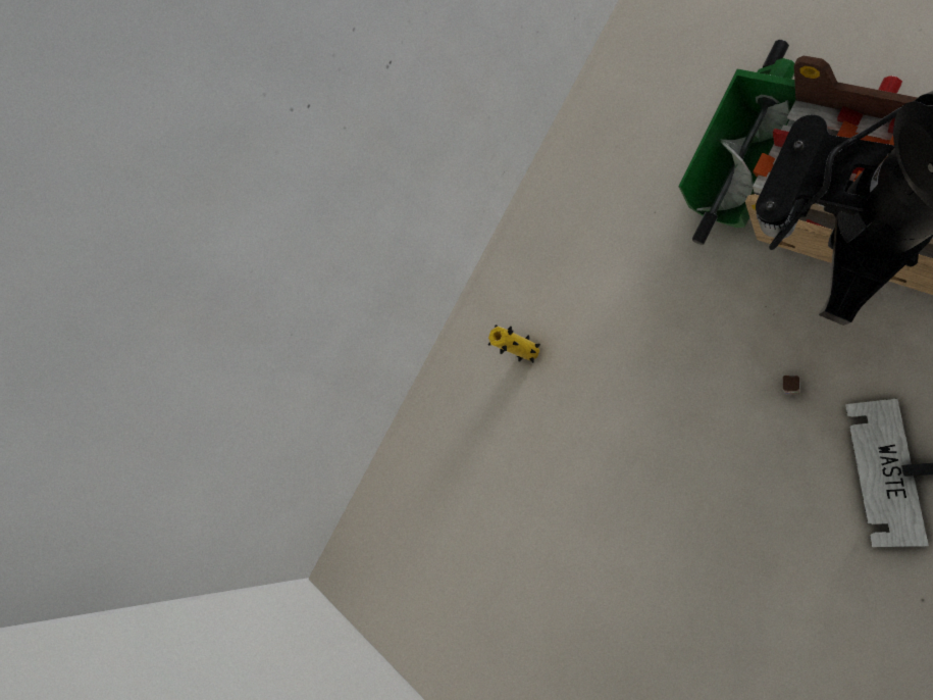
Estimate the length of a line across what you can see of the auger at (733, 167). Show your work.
Real size ≈ 16.4 cm
Endpoints: (696, 243), (769, 98)
Apparent size = √((769 − 696)² + (243 − 98)²) = 162 px
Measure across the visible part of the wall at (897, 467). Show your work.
Real size ≈ 13.2 cm
Endpoints: (885, 400), (913, 546)
Apparent size = √((913 − 885)² + (546 − 400)²) = 149 px
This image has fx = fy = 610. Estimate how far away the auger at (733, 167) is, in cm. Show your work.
Depth = focal length × real size / apparent size = 610 × 16.4 / 162 = 61.8 cm
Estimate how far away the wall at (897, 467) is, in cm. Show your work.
Depth = focal length × real size / apparent size = 610 × 13.2 / 149 = 54.0 cm
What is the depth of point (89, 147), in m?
0.414
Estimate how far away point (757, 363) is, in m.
0.641
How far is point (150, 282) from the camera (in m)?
0.487
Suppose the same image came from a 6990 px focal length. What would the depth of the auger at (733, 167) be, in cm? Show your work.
Depth = focal length × real size / apparent size = 6990 × 16.4 / 162 = 707.6 cm
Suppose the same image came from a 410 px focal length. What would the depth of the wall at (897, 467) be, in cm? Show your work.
Depth = focal length × real size / apparent size = 410 × 13.2 / 149 = 36.3 cm
